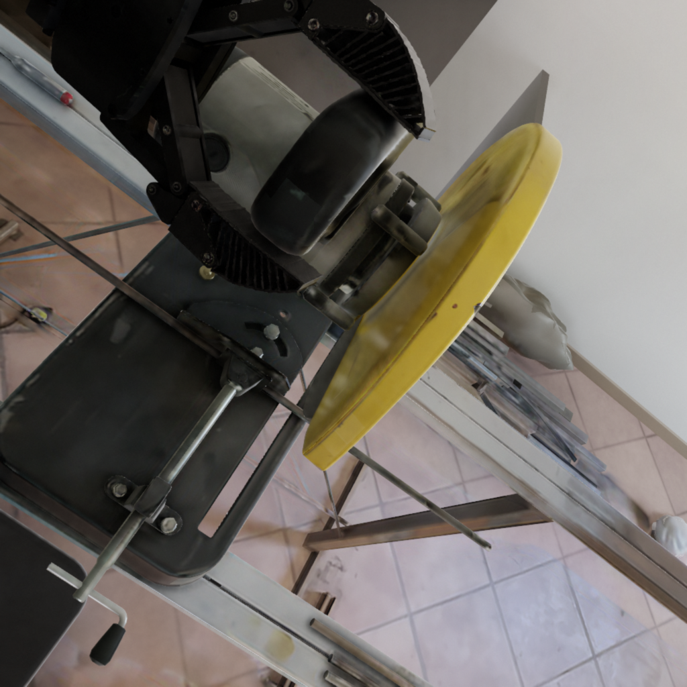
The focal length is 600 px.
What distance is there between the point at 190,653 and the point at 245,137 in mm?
1336

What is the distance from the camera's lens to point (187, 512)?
1.774ft

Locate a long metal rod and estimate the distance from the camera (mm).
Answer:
(172, 321), 588 mm

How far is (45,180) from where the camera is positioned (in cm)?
164.4

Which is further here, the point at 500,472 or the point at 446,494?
the point at 446,494

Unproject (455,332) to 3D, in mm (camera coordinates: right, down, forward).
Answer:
(61, -6, 330)

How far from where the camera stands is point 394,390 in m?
0.34

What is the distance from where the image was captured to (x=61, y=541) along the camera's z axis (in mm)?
1358

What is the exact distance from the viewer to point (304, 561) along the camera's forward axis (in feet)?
5.21

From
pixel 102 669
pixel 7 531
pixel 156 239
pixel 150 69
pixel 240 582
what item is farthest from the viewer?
pixel 156 239

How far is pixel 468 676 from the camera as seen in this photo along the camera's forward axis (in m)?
1.67

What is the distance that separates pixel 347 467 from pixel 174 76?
5.044ft

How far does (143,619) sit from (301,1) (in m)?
1.44

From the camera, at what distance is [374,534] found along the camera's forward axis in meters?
1.27

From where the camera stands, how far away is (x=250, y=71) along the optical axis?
1.379 ft

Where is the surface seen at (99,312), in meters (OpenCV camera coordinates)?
(-0.231, -0.030, 0.569)

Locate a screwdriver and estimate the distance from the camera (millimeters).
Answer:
(33, 70), 680 millimeters

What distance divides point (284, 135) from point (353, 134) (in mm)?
195
